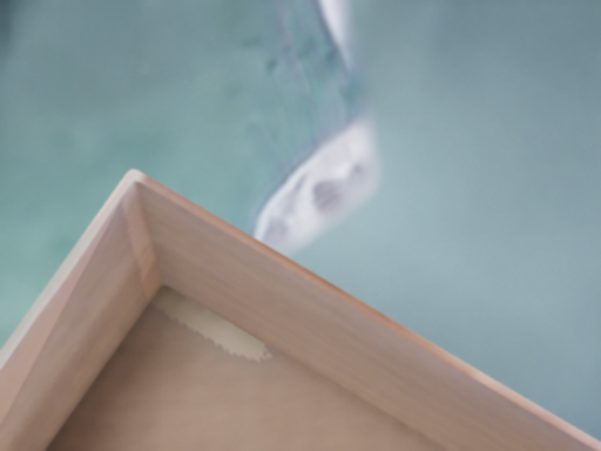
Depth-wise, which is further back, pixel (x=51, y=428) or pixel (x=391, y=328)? Pixel (x=51, y=428).
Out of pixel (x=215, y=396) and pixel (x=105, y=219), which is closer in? Pixel (x=105, y=219).
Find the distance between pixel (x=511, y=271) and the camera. 148 centimetres.
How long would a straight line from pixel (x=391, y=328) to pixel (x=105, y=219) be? 16 centimetres.
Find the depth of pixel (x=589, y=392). 146 centimetres.
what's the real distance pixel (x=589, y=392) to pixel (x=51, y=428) 41 centimetres.
